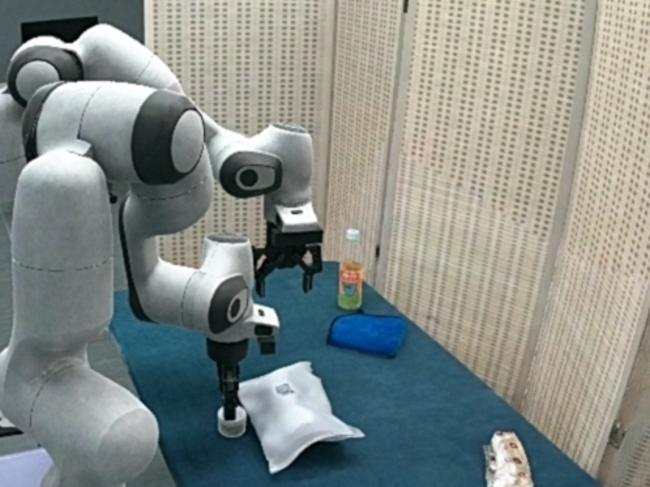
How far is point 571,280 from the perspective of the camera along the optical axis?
1451mm

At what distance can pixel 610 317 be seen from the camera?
1226mm

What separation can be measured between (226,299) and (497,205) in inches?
33.06

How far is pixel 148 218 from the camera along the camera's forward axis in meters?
0.872

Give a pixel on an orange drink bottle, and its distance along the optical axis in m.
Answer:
(349,269), 1.697 m

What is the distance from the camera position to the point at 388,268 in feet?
6.114

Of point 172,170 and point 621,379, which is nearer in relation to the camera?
point 172,170

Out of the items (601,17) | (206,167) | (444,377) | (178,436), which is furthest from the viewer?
(444,377)

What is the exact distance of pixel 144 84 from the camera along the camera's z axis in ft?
3.468

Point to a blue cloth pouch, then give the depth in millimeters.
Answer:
[379, 328], 1624 millimeters

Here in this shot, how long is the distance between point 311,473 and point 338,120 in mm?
1213

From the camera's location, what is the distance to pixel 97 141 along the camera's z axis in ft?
2.223

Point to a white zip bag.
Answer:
(303, 379)

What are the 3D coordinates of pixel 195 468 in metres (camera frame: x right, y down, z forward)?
(-0.226, 0.394, 1.150)

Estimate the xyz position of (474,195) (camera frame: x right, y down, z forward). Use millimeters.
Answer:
(362, -120, 1647)

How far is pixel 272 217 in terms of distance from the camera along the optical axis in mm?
1250

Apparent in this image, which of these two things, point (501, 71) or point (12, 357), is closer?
point (12, 357)

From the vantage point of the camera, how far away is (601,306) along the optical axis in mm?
1275

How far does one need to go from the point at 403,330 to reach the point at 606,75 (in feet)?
2.458

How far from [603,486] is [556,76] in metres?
0.860
